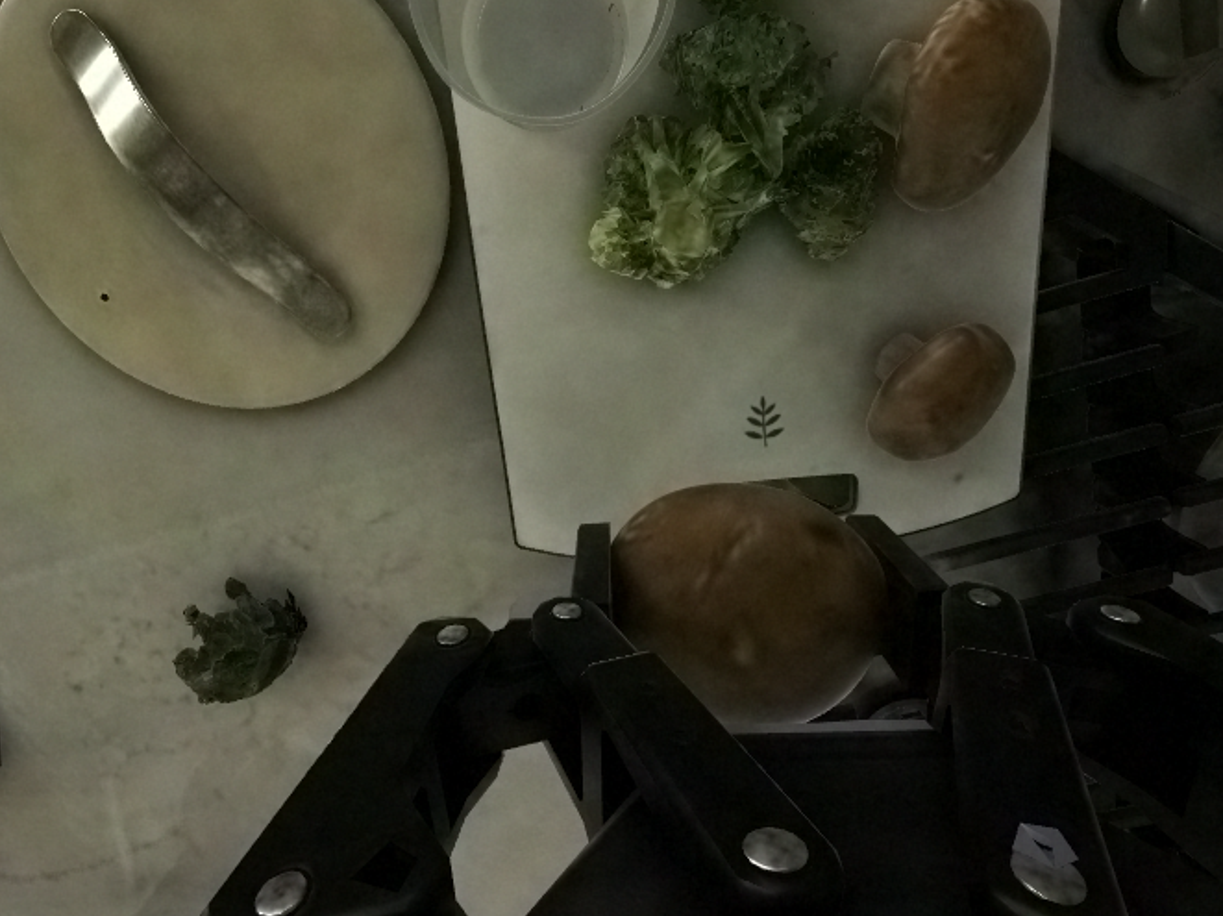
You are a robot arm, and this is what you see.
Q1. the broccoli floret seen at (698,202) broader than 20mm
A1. Yes

